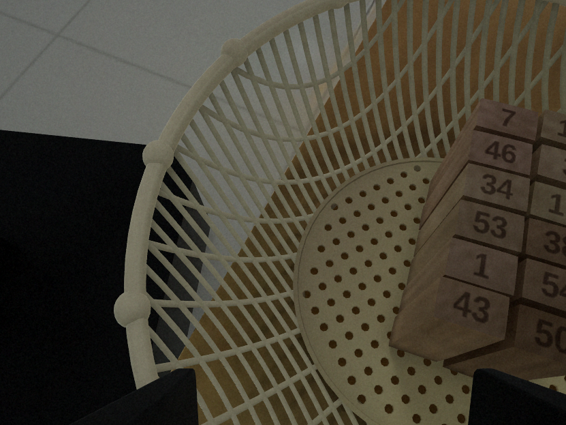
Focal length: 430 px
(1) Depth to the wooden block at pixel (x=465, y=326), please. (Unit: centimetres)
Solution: 12.8
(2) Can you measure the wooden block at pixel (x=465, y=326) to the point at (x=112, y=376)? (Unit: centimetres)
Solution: 65.2
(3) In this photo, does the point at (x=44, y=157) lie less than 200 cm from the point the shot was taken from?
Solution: Yes
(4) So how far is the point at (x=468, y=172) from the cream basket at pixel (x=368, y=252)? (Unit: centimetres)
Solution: 7.1
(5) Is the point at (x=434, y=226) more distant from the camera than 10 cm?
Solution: Yes
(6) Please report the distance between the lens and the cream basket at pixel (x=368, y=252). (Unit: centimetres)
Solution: 20.8
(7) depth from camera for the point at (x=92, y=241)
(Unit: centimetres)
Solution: 75.1
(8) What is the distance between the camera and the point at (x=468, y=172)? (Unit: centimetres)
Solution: 15.0
